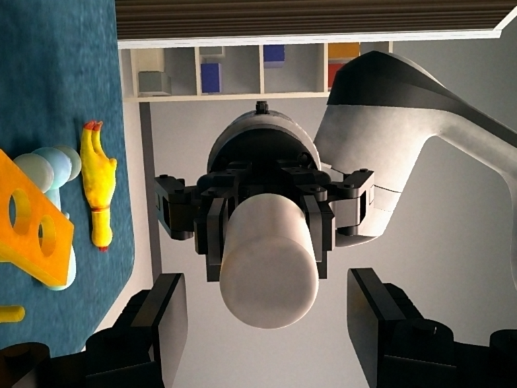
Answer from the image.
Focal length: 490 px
- The yellow test tube rack near (x=18, y=248) — how far ahead of the fingertips along the approach axis?
A. 0.077 metres B. 0.290 metres C. 0.149 metres
- A
- In the approach direction, what's the distance between the fingertips and the white cup?
A. 0.047 metres B. 0.022 metres
- B
- right of the claw: the yellow test tube rack near (x=18, y=248)?
A. Yes B. No
- B
- Is it a move to the right to line the TCP up with the point at (x=7, y=118)?
A. Yes B. No
- B
